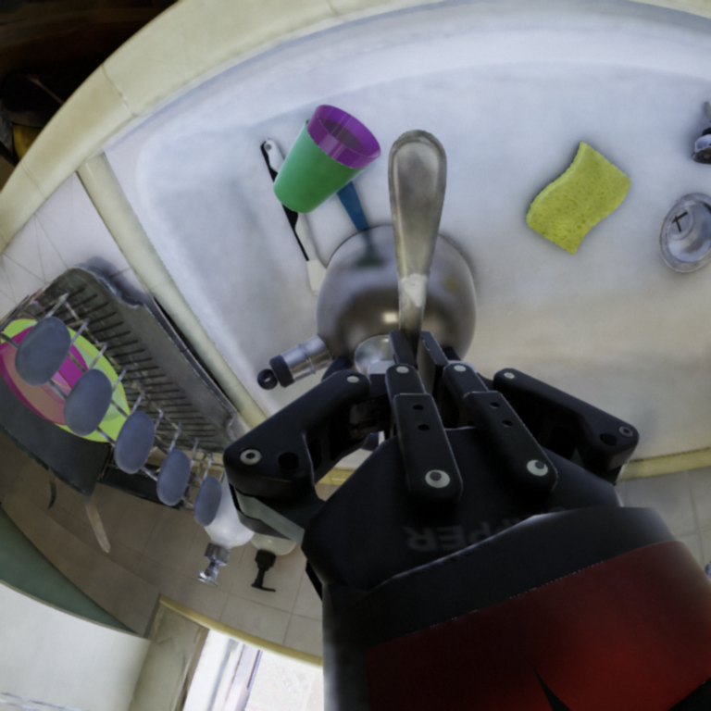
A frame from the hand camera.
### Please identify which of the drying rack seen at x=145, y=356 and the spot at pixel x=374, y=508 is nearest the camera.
spot at pixel x=374, y=508

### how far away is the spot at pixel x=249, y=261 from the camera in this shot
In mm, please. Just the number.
385

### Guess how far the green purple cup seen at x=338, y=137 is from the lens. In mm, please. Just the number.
326

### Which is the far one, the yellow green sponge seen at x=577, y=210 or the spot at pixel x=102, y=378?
yellow green sponge seen at x=577, y=210

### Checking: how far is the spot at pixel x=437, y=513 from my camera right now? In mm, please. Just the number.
69

